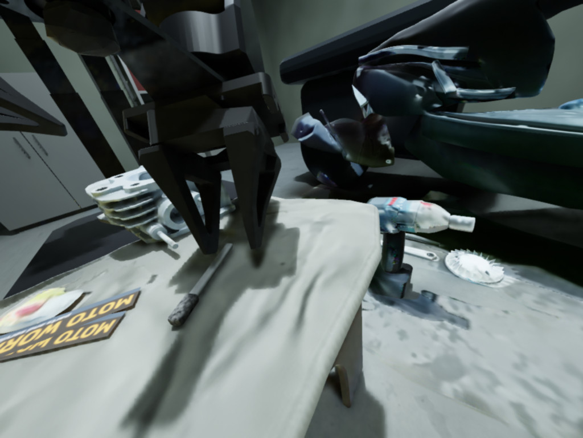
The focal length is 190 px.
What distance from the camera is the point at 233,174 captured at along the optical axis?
114mm

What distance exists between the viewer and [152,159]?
0.381ft

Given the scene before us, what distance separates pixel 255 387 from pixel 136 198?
21.3 centimetres

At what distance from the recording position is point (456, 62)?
0.447m

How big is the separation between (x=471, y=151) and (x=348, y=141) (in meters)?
0.428

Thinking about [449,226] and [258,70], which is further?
[449,226]

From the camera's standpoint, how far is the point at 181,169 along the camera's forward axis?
127 mm

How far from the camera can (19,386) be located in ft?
0.334

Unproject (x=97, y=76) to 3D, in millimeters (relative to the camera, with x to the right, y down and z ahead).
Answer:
(-506, -371, 484)

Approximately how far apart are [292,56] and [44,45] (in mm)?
858

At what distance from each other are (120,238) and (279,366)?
0.622m

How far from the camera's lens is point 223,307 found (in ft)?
0.399

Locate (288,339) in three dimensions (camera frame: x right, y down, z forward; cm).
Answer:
(-0.2, 6.3, 9.8)

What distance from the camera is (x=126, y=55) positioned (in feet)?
0.283

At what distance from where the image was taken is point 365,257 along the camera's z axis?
0.457ft

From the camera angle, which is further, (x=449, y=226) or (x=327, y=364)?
(x=449, y=226)

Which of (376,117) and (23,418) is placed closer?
(23,418)
